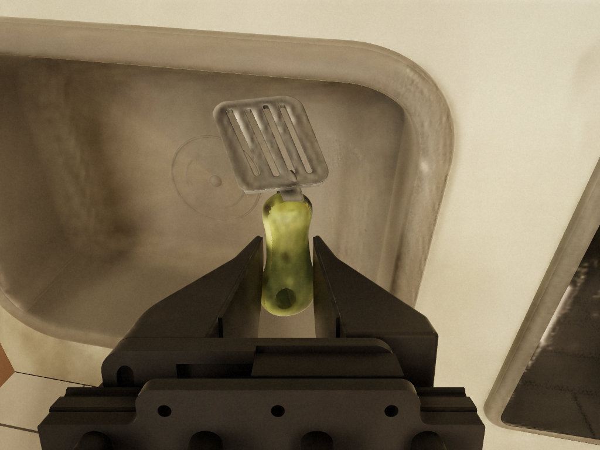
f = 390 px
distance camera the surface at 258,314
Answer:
5.7 inches.
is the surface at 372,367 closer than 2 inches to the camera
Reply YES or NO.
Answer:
NO.
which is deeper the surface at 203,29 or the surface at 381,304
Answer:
The surface at 203,29.
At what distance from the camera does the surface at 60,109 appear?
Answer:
9.4 inches.
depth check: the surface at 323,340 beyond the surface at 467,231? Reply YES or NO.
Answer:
NO.
